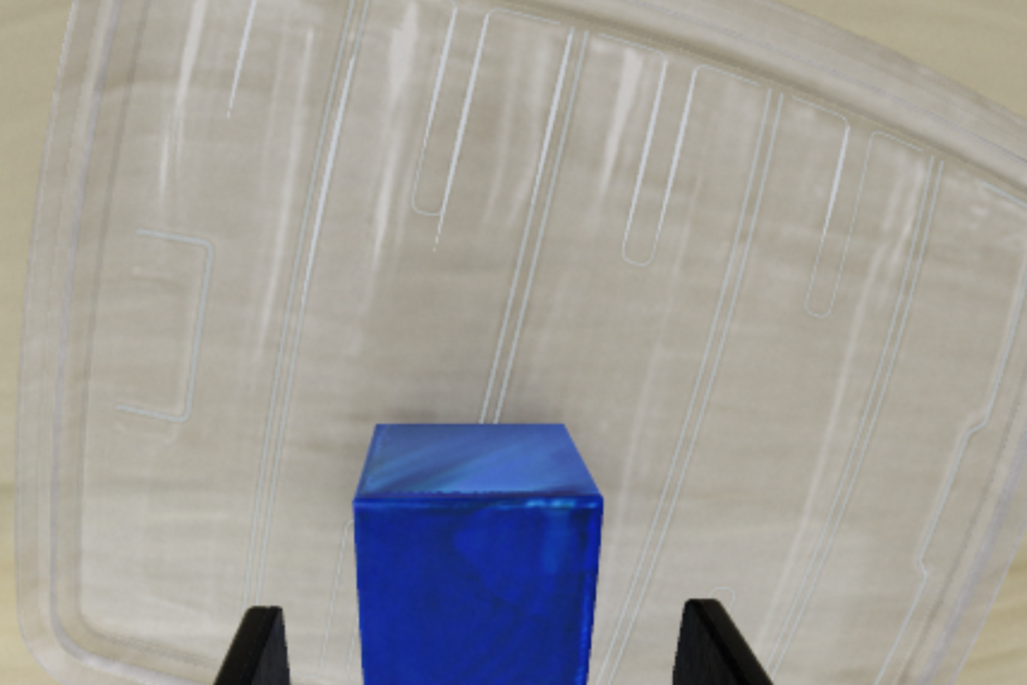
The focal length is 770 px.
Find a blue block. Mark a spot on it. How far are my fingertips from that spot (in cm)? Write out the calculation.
Where the fingertips would meet: pixel (482, 630), depth ≈ 14.3 cm
Blue block: pixel (434, 532), depth ≈ 14.8 cm
Forward = object depth − fingertip depth = 14.8 − 14.3 = 0.5 cm
Right of the fingertips ≈ -0.9 cm
Down from the fingertips ≈ -1.8 cm
Distance = √(forward² + right² + down²) = √(0.5² + (-0.9)² + (-1.8)²) = 2.1 cm
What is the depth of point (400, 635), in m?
0.155
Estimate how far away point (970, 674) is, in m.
0.228
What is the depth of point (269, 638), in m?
0.121
